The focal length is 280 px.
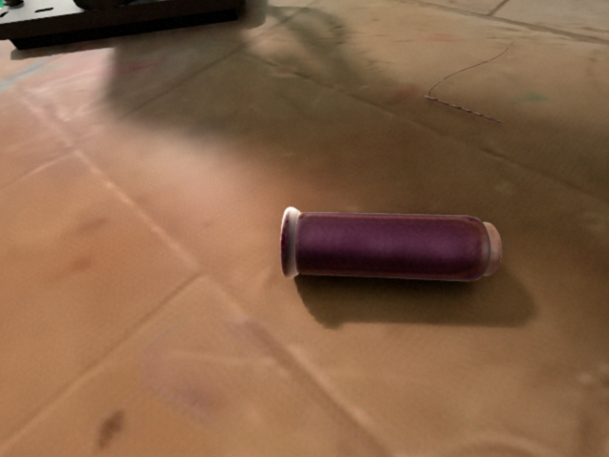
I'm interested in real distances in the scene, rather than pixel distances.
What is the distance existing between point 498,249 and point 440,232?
0.02 metres

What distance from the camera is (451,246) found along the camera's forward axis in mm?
75

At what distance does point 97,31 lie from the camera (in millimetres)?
213

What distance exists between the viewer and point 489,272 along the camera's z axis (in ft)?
0.26

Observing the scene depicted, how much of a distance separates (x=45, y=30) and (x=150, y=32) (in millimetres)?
75

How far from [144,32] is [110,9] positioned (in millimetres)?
23

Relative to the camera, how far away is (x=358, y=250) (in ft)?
0.26

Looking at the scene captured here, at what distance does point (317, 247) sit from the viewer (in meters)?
0.08

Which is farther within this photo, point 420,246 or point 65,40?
point 65,40

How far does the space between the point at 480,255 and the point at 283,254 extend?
0.05m

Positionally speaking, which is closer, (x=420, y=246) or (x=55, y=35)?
(x=420, y=246)

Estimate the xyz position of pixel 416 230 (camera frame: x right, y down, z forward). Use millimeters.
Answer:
(32, 1, 78)

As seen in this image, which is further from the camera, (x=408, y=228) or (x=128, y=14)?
(x=128, y=14)

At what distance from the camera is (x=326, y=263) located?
8.1cm

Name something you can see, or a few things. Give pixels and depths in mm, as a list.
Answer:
- purple thread spool (467, 259): 75 mm

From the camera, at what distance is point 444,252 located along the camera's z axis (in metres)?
0.08

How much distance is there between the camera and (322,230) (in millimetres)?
80

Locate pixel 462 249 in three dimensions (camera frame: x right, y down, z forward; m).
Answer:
(0.043, 0.006, 0.075)
